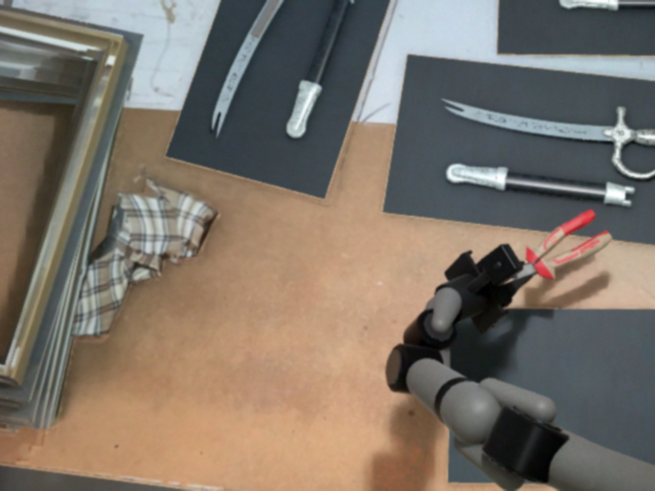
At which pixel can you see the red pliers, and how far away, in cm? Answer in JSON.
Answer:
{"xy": [548, 241], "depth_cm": 252.6}

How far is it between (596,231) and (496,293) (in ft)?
0.91

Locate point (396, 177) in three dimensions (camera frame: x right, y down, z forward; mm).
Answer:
(102, -101, 2709)

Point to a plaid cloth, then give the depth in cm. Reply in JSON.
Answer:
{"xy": [150, 231], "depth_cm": 270.2}

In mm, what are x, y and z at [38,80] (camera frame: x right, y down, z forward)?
(-428, -245, 2700)

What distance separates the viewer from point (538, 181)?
2666 millimetres

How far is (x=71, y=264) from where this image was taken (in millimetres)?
2529

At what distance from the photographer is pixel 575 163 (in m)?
2.68

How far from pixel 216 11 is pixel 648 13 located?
2.173 feet

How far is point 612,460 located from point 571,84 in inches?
30.79

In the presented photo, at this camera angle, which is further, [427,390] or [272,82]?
[272,82]

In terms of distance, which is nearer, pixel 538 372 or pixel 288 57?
pixel 538 372

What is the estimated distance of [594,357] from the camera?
259.5 cm

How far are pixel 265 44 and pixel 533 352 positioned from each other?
2.082 ft

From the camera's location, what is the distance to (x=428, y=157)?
2713mm

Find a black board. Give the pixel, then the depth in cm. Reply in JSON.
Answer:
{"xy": [442, 148], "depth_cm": 271.4}

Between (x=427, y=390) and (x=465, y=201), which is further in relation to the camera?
(x=465, y=201)

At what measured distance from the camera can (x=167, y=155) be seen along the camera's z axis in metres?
2.76

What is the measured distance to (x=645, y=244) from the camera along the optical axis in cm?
263.6

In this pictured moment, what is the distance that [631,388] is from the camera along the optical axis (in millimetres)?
2576
